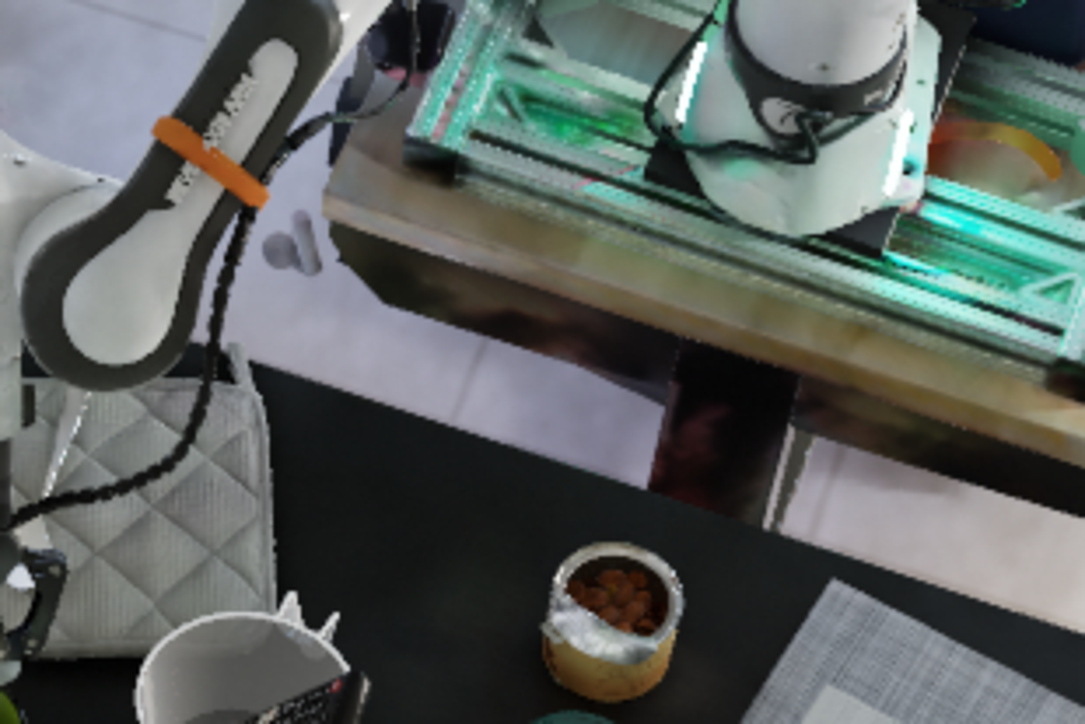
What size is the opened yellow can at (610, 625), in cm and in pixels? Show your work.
True size ≈ 10.4 cm
Edge pixels: (593, 702), (629, 543)
Apparent size = √((629 − 593)² + (702 − 543)²) = 163 px
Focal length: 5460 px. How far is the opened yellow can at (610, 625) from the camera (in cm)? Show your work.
Distance from the camera = focal length × true size / apparent size = 5460 × 10.4 / 163 = 348.4 cm
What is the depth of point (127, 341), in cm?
307.2
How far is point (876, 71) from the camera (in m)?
3.581
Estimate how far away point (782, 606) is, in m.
3.563
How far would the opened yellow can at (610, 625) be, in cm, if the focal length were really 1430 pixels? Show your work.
Distance from the camera = focal length × true size / apparent size = 1430 × 10.4 / 163 = 91.2 cm
